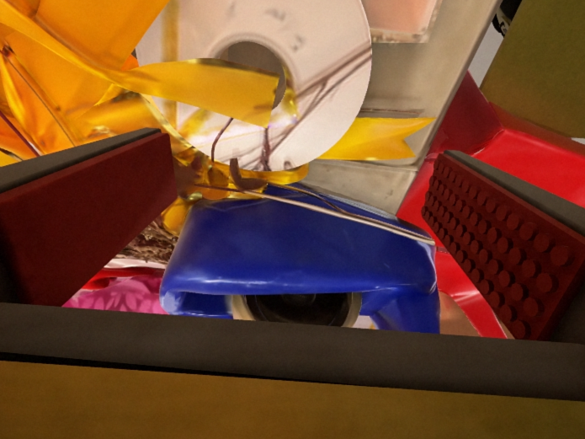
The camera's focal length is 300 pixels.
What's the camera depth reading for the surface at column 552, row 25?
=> Approximately 39.6 cm.
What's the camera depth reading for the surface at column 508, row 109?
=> Approximately 48.4 cm.
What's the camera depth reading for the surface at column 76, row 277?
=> Approximately 5.8 cm.
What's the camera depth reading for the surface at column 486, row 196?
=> Approximately 6.3 cm.
